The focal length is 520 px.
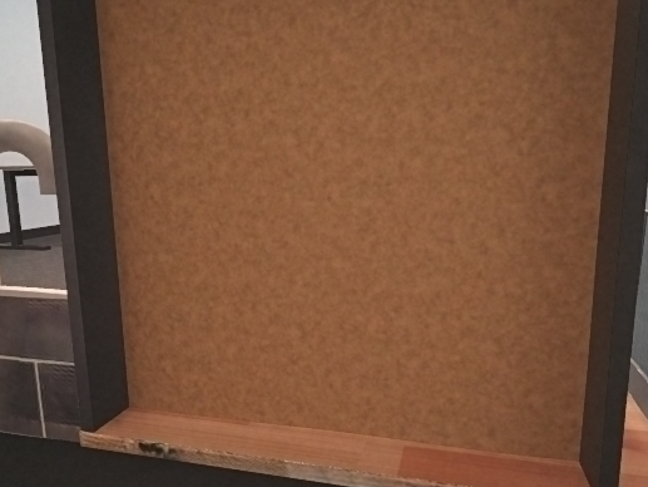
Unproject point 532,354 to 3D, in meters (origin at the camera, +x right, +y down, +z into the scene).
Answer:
(0.127, 0.068, 0.312)

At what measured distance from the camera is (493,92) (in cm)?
29.6

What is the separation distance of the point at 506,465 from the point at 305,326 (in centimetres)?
15.3

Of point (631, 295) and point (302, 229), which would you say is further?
point (302, 229)

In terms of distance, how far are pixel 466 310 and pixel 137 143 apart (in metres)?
0.248

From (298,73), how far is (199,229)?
12.3 centimetres

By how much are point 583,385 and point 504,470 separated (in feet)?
0.228

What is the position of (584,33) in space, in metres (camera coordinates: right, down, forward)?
(0.141, -0.113, 0.281)

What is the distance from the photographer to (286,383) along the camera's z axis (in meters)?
0.360

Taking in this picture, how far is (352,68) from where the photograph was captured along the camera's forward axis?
317 mm

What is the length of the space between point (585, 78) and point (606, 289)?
0.115m

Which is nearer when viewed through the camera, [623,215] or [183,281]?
[623,215]

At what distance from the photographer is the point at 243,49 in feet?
1.089

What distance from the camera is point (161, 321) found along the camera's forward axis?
37.7 centimetres

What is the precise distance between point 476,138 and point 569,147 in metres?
0.051

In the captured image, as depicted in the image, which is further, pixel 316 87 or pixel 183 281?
pixel 183 281

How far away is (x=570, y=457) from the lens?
0.316 m

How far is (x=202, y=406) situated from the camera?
1.243 feet

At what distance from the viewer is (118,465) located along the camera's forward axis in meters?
0.369

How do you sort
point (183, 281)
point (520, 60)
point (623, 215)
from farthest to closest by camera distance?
point (183, 281), point (520, 60), point (623, 215)

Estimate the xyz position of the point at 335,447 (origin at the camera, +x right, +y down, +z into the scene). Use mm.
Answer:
(7, 134, 335)

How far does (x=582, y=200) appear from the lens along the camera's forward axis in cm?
29.3

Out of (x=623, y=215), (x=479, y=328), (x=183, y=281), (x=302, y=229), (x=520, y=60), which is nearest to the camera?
(x=623, y=215)
